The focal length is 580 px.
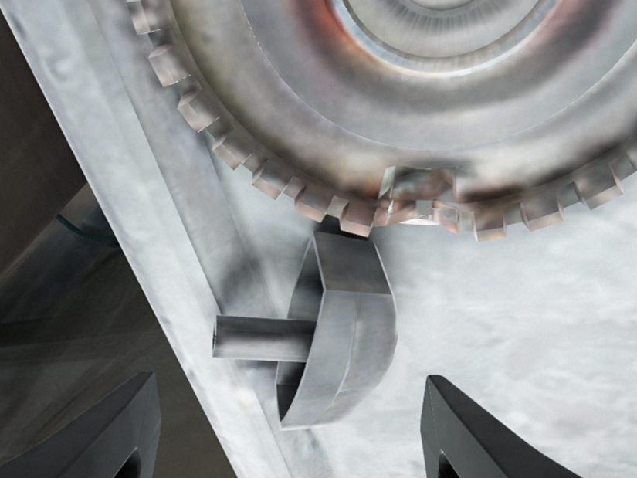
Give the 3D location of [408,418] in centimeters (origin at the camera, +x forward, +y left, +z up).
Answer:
(15.6, -2.4, -4.8)

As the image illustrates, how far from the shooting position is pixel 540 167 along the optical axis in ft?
0.316

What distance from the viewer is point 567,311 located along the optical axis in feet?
0.425

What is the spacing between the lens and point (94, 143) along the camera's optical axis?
0.346 feet

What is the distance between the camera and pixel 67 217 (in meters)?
0.830

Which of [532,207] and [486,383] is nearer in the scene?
[532,207]

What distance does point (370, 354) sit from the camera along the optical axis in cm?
12.0

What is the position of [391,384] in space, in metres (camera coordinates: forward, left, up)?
(0.149, -0.019, -0.037)

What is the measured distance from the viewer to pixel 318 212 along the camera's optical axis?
3.84 inches

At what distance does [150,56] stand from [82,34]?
0.059ft

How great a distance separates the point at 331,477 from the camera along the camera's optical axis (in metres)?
0.174

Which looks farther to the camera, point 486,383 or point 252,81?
point 486,383

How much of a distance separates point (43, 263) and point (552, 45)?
2.458 ft

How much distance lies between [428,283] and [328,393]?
0.033 m

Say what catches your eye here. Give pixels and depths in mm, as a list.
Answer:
- grey knob (330, 381): 119 mm

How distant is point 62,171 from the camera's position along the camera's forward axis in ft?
1.842

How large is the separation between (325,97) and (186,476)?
0.376 meters

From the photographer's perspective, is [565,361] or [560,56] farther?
[565,361]
